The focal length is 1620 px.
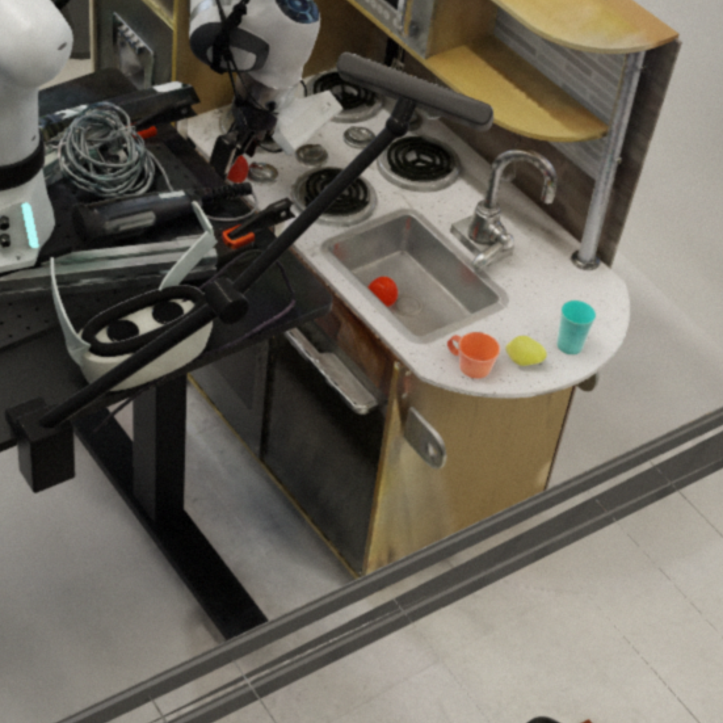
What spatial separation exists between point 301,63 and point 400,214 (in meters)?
0.32

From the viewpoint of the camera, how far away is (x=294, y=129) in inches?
91.87

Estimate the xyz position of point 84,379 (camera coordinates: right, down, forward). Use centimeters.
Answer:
(-34.4, 2.3, 200.6)

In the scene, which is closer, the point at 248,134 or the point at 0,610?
the point at 248,134

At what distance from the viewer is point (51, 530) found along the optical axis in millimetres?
2714

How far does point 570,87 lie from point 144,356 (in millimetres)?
855

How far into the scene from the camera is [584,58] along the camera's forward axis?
89.91 inches

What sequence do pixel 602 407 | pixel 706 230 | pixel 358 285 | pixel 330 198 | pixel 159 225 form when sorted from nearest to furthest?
pixel 330 198
pixel 159 225
pixel 358 285
pixel 602 407
pixel 706 230

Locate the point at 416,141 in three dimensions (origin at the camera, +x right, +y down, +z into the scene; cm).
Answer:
(8.9, -35.4, 259.9)

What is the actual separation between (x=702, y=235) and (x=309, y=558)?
121.5 centimetres

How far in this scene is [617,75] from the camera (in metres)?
2.24

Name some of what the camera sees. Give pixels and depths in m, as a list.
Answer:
- black corded cylinder (163, 206): 2.165 m
- grey cable (95, 121): 2.256 m
- orange cup (474, 348): 2.288 m
- faucet (518, 154): 2.324 m

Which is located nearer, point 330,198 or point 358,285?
point 330,198

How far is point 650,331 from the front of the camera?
320.1cm

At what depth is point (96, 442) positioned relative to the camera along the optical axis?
9.217ft

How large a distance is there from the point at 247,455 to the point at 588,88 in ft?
3.12

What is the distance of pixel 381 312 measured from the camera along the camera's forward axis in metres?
2.34

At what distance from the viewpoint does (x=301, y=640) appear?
2.61 m
